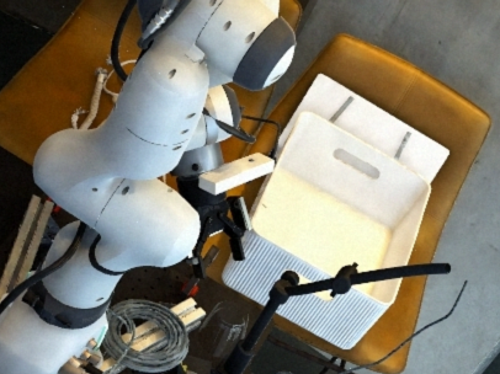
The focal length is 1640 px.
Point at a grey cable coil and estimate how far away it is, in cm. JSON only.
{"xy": [132, 310], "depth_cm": 262.6}
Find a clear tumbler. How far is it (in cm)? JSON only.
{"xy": [234, 326], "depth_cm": 268.9}
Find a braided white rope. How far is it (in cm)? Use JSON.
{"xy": [94, 106], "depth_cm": 310.4}
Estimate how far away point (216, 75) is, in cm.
230.2
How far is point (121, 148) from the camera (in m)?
2.167
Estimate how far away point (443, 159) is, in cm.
320.8
